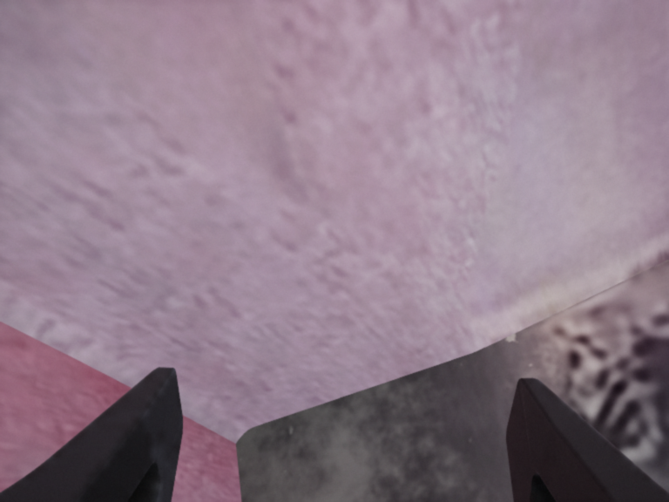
Measured sideways from the fingers, the position of the spot at (534, 341) is 11 cm right.
The distance from the fingertips to the spot at (366, 334) is 24 cm.
To center on the spot at (154, 351), the arm must translate left.
The forward offset of the spot at (534, 341) from the gripper's fingertips along the gripper's axis is 20 cm.
